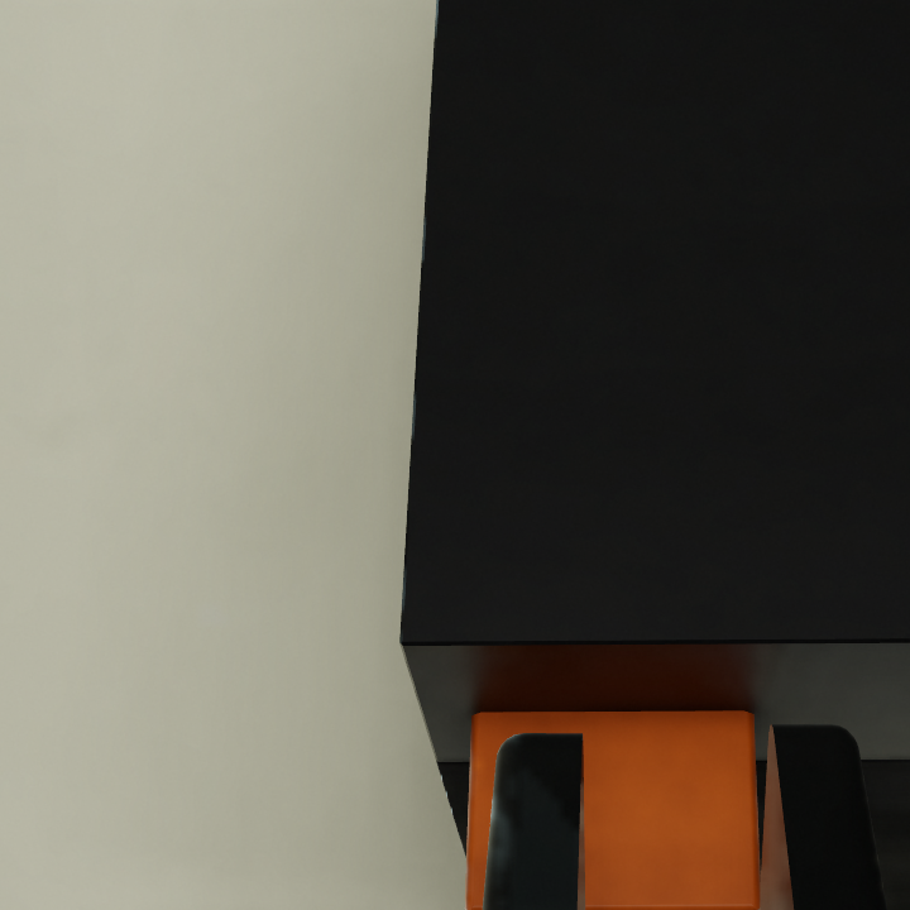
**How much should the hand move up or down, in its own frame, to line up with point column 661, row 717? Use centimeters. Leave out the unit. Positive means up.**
-1.7

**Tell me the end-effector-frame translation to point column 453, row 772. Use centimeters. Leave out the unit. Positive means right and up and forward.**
-2.2, -3.3, 4.5

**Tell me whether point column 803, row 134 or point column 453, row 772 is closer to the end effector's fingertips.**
point column 453, row 772

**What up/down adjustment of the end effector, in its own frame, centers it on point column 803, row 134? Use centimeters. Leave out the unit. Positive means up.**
2.9

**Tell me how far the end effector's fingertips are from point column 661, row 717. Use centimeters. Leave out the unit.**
3.8

